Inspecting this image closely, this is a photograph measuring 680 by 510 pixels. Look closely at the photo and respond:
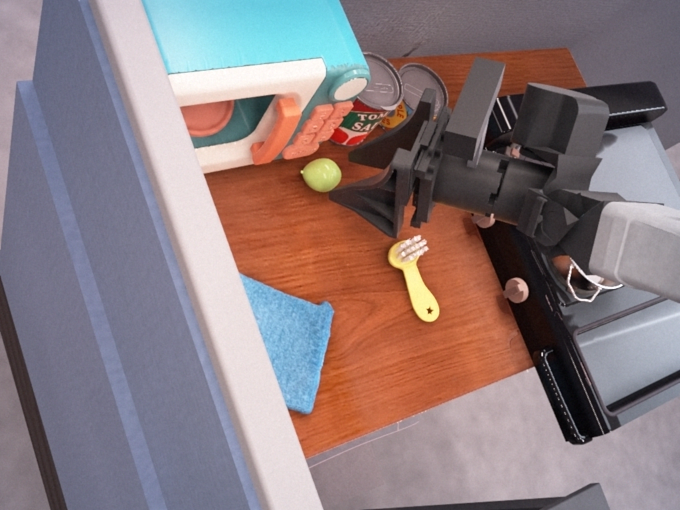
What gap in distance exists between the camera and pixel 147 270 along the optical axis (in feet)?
1.46

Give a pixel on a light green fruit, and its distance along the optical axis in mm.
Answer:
(323, 174), 684 mm

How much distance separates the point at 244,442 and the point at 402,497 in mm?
1173

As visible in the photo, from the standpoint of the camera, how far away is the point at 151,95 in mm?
424

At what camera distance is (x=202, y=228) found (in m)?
0.41

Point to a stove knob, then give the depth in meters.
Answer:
(519, 293), 0.744 meters

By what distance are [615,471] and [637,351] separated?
110.8 cm

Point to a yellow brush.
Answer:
(401,251)

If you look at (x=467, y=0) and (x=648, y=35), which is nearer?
(x=467, y=0)

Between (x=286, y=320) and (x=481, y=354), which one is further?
(x=481, y=354)

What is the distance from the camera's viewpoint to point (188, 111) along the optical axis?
62.0 centimetres

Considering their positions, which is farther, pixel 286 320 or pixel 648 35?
pixel 648 35

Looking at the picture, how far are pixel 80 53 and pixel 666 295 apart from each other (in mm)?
431

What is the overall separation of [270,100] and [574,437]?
0.46 m

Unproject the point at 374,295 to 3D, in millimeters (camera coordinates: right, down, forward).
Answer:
(36, 41, 700)

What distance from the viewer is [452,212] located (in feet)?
2.58

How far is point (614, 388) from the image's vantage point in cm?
76.9

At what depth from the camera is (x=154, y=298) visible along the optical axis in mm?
447

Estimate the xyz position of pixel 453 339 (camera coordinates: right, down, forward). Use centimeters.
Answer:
(12.0, 8.9, 72.5)

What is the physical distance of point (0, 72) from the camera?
1.39 metres
